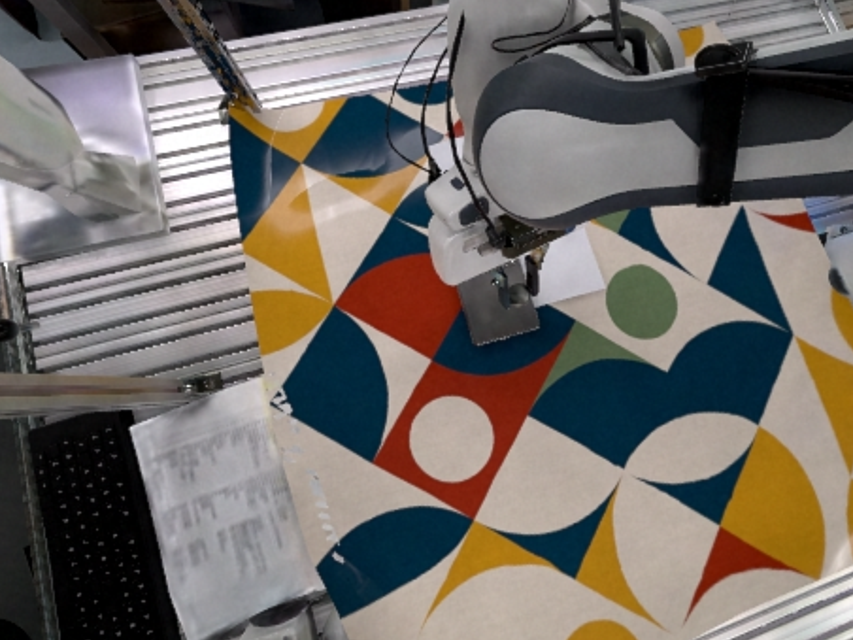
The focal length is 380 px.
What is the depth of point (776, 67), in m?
0.15
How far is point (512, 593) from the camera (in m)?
0.53
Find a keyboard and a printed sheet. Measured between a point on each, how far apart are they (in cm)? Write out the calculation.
Keyboard: pixel (72, 454), depth: about 48.5 cm
Printed sheet: pixel (223, 552), depth: about 49.6 cm
Offset in the image plane: about 22.7 cm
Depth offset = 49.6 - 48.5 = 1.1 cm
Distance = sqrt(offset in the image plane^2 + depth offset^2) = sqrt(22.7^2 + 1.1^2) = 22.7 cm
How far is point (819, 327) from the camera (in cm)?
62.8
